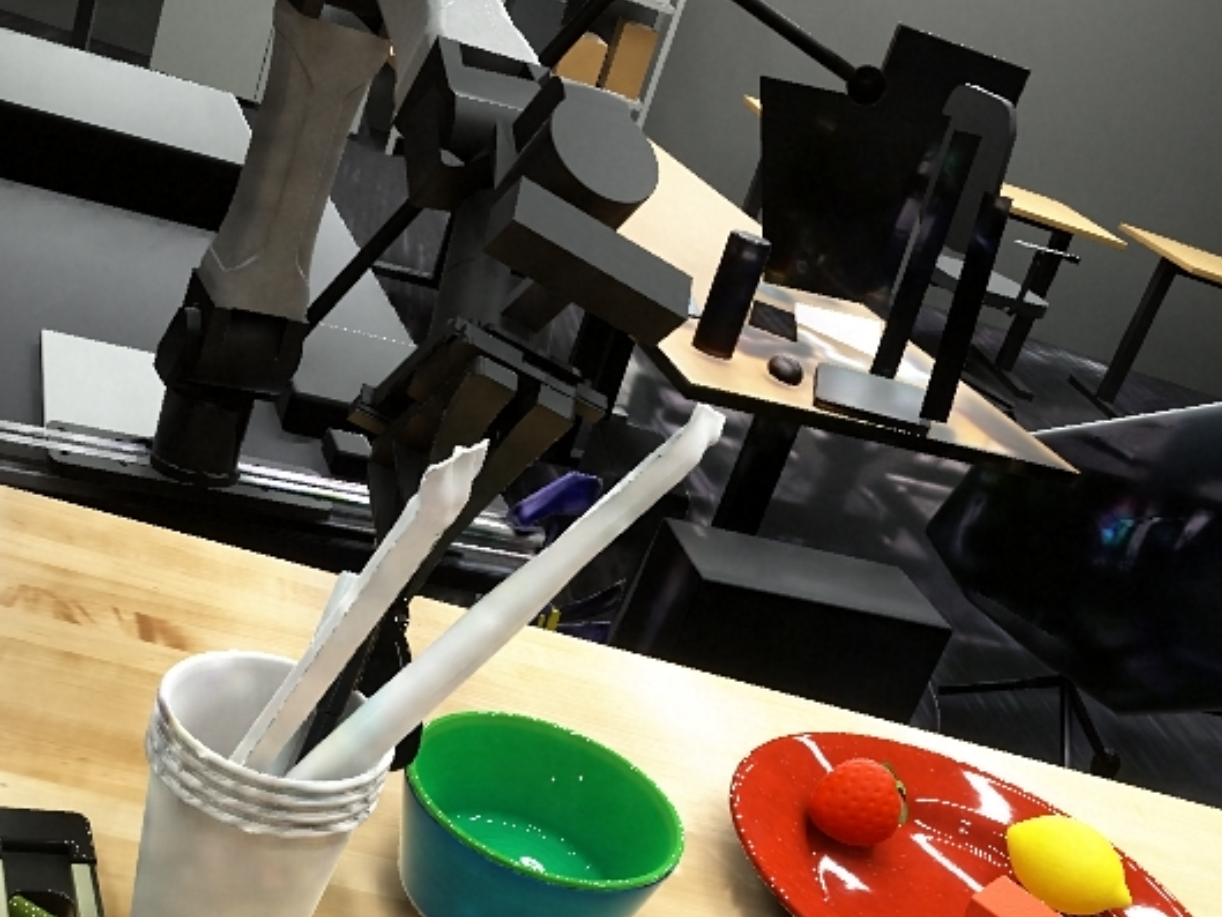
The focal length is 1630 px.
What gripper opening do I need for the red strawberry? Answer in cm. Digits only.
4.6
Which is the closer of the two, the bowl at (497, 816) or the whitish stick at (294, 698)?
whitish stick
